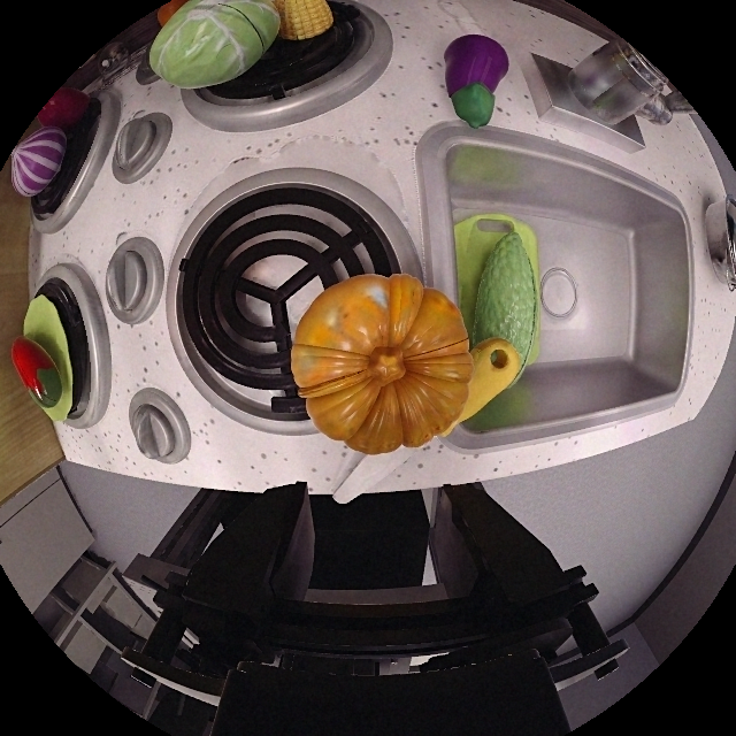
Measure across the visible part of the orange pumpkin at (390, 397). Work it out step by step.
True size ≈ 4.9 cm
Endpoints: (308, 414), (467, 383)
Size in the image = √((467 − 308)² + (414 − 383)²) = 162 px
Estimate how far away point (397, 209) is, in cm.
12.4
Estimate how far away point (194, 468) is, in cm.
16.1
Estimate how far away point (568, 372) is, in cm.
20.4
